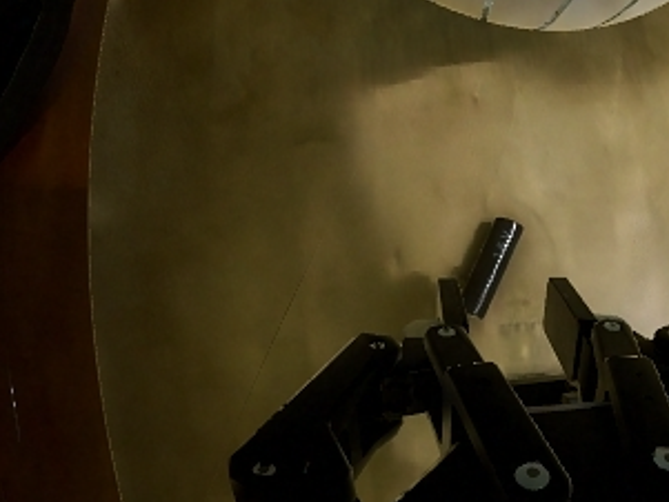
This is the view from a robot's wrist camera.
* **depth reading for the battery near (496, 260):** 21.3 cm
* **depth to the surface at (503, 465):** 7.1 cm
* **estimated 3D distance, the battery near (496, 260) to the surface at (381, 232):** 5.9 cm
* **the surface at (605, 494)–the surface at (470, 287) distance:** 15.3 cm
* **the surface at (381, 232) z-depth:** 23.8 cm
